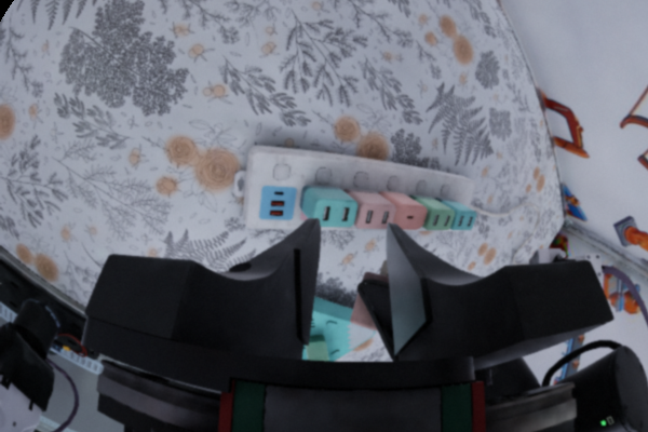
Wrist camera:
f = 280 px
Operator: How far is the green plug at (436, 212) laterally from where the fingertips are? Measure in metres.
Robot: Roughly 0.091 m to the right for the green plug at (436, 212).
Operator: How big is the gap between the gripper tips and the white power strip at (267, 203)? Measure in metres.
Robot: Approximately 0.140 m.
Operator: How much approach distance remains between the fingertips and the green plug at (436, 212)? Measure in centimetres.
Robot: Approximately 9.1 cm.
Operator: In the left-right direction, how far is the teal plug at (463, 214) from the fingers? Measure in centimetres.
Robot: Maybe 13.2 cm to the right.
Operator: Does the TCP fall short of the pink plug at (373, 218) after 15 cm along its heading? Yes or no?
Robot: No.
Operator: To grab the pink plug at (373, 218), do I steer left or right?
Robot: Going by the photo, right.
